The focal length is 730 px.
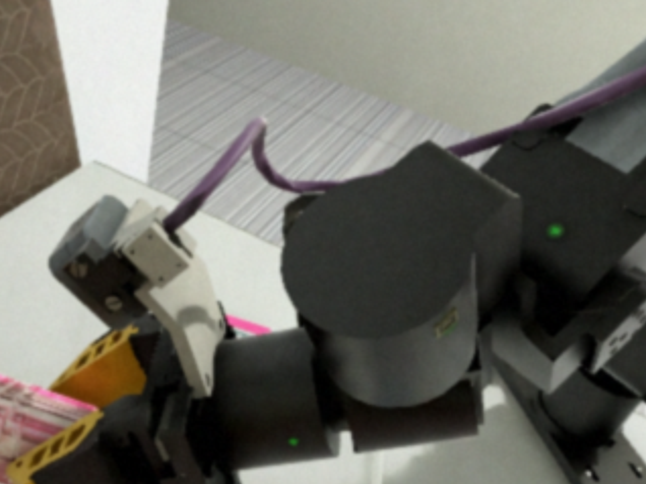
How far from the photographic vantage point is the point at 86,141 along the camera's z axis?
3.339ft

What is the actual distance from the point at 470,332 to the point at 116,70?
2.933 feet

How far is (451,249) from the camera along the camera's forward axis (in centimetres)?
21.7

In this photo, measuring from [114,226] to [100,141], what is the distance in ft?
2.69

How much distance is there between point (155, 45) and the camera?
3.616ft

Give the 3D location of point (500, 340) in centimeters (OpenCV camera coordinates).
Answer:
(7.0, 4.1, 30.4)

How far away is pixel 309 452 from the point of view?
28.9 centimetres

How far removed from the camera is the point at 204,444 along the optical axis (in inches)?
11.23

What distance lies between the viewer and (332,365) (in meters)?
0.24

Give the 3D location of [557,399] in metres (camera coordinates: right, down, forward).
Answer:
(0.185, 0.128, 0.604)

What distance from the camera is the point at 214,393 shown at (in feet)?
0.94

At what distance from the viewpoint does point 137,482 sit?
0.27 m

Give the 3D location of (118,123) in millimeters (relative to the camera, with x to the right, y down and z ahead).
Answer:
(-305, -176, 1085)

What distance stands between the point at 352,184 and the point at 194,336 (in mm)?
88

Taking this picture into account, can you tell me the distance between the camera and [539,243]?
29.3cm

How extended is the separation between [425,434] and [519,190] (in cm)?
10.3
